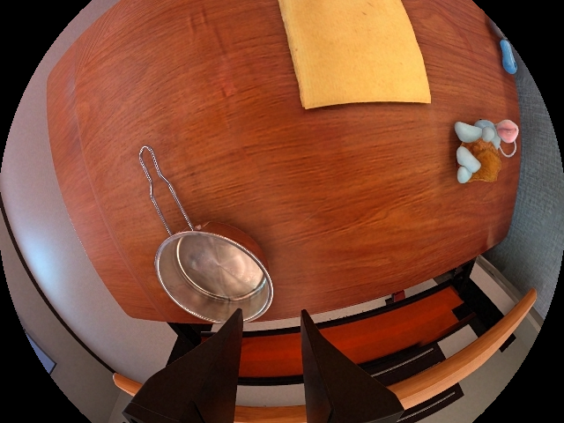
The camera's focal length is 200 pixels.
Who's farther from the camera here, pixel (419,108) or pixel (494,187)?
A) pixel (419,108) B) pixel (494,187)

B

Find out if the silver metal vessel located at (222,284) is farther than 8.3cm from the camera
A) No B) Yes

B

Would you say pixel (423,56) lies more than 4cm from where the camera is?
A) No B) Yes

B

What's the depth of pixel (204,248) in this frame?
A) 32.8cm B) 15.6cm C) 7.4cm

B

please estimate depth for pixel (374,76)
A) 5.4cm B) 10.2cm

B

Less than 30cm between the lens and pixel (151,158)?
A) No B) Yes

B

